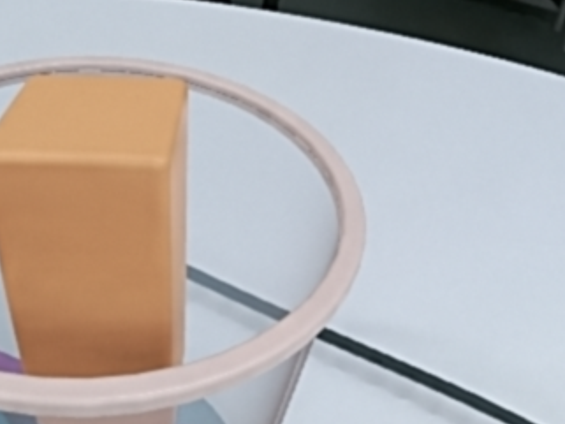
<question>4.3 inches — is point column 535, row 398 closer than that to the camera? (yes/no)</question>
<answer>no</answer>
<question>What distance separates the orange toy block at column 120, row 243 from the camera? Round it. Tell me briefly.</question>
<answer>4 inches from the camera.</answer>
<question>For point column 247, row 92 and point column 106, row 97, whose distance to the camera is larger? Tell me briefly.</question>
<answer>Farther: point column 247, row 92</answer>
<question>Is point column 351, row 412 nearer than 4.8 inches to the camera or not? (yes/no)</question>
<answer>no</answer>
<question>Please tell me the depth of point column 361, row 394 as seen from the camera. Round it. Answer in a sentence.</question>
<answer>The camera is 9 inches from point column 361, row 394.</answer>
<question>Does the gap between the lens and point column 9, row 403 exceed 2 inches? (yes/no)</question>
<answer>yes</answer>
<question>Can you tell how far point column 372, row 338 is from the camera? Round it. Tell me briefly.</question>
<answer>Approximately 10 inches.</answer>
